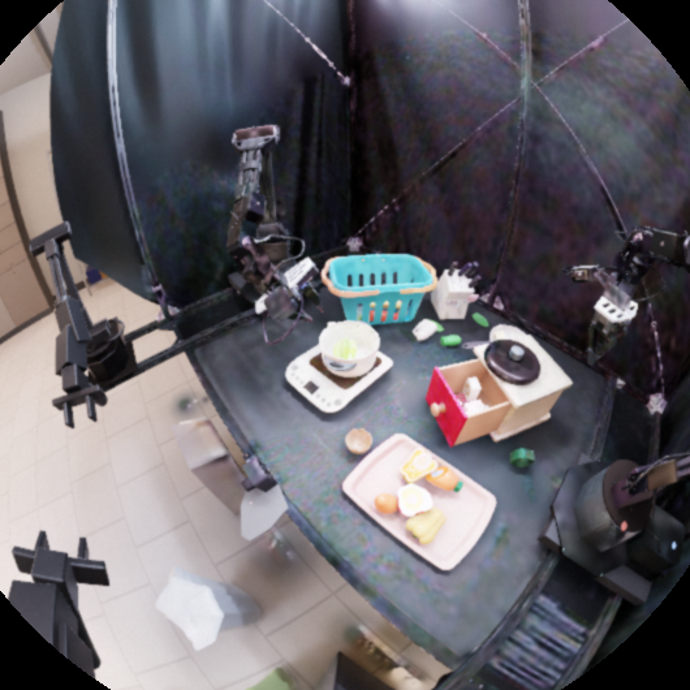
- What is the depth value of the surface at x=483, y=293?
Options: 813 millimetres | 513 millimetres
- 813 millimetres
- Find the distance between the black toy pot lid at x=517, y=359 and the camera.
Options: 219 millimetres | 452 millimetres | 934 millimetres
- 452 millimetres
- For this image, determine the depth of the orange yellow toy food at x=422, y=469.
Options: 423 millimetres | 1925 millimetres | 902 millimetres
- 423 millimetres
- Looking at this photo, is the white kitchen appliance at x=305, y=374 farther from the camera than the surface at x=479, y=496?
Options: No | Yes
- Yes
- Checking: how far is the surface at x=594, y=499 from my camera right now?
Options: 273 millimetres | 596 millimetres
- 273 millimetres
